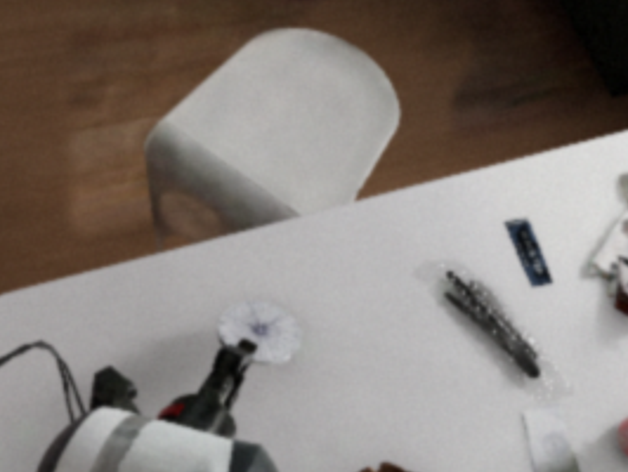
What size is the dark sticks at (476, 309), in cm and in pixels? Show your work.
Real size ~ 25.5 cm
Edges: (433, 259), (553, 400)
Size in pixels = sqrt((553 - 433)**2 + (400 - 259)**2) = 185 px
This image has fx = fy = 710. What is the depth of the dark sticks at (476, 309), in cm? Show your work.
Distance from the camera = focal length * real size / size in pixels = 710 * 25.5 / 185 = 97.9 cm
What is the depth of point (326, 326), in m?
0.949
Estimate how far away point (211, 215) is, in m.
1.253
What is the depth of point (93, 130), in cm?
183.0
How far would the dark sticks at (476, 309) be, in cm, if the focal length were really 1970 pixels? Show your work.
Distance from the camera = focal length * real size / size in pixels = 1970 * 25.5 / 185 = 271.5 cm
